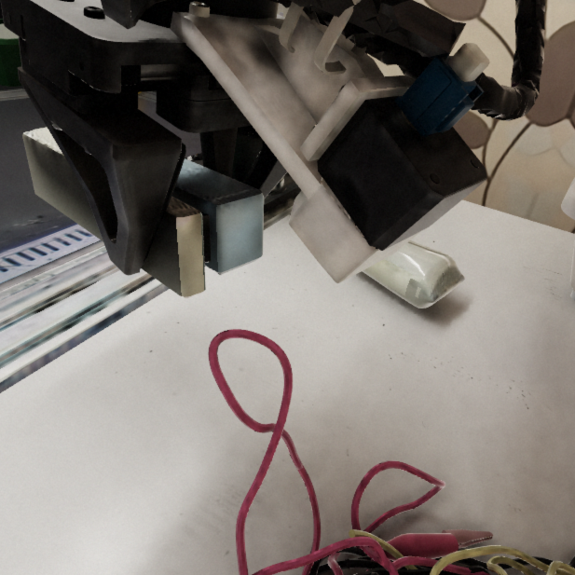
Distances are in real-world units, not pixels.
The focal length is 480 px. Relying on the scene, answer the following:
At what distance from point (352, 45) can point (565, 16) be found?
620 millimetres

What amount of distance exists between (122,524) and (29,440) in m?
0.073

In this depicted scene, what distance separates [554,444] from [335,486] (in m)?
0.150

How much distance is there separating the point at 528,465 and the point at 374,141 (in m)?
0.254

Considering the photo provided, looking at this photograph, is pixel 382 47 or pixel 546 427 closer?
pixel 382 47

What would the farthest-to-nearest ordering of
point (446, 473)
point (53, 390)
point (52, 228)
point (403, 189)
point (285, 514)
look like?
point (52, 228), point (53, 390), point (446, 473), point (285, 514), point (403, 189)

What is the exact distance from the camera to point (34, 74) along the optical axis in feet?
0.529

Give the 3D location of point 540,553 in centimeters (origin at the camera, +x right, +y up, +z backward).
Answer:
(12.8, -13.3, -23.9)

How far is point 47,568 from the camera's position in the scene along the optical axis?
8.47 inches

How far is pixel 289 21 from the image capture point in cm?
12.5

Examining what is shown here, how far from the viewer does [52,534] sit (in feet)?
0.744

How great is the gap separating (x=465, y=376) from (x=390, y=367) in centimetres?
5.7

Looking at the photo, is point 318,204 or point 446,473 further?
point 446,473

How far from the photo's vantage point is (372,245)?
125 mm

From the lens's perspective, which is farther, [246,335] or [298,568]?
[298,568]

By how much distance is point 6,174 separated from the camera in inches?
21.01

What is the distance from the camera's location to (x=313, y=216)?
5.29 inches

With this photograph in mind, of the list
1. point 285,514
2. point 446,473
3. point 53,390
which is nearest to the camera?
point 285,514

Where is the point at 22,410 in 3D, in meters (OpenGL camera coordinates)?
(-0.145, -0.067, -0.281)

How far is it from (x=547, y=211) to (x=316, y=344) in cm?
51.2

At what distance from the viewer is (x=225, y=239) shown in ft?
0.651

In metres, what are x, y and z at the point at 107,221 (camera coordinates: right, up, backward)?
(-0.072, 0.028, -0.198)

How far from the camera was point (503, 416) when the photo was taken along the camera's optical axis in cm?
31.5
